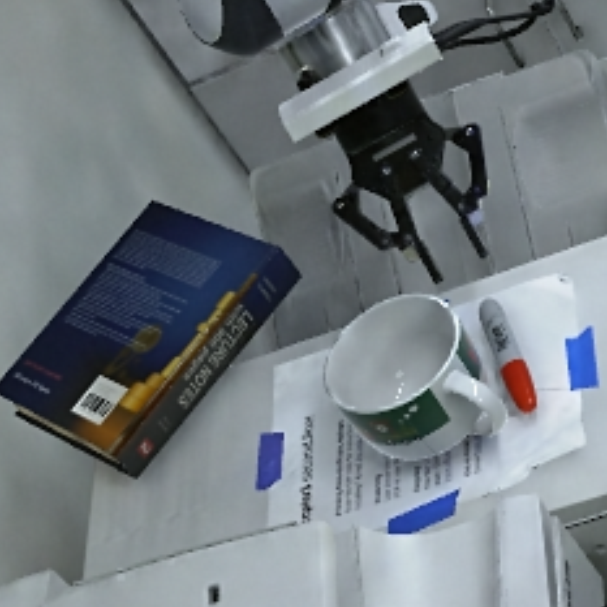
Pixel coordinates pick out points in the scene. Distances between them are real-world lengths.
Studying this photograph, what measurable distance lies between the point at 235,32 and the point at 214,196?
1305mm

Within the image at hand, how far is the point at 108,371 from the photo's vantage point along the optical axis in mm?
2100

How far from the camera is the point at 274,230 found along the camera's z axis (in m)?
2.233

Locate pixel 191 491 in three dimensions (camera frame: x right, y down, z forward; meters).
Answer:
(-0.095, 0.160, 2.007)

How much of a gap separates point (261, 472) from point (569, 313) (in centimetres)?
28.9

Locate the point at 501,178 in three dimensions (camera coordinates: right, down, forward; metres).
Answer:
(0.178, -0.112, 2.135)

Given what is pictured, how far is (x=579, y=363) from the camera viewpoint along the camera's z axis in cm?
188.8

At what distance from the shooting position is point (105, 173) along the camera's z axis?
2785mm

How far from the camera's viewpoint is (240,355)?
213.2 cm

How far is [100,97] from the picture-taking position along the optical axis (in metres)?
2.845

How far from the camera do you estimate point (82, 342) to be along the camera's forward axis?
2.145 m

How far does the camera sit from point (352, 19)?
1.880 meters

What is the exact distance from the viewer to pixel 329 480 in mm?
1936

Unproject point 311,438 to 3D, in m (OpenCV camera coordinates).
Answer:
(0.007, 0.114, 1.979)
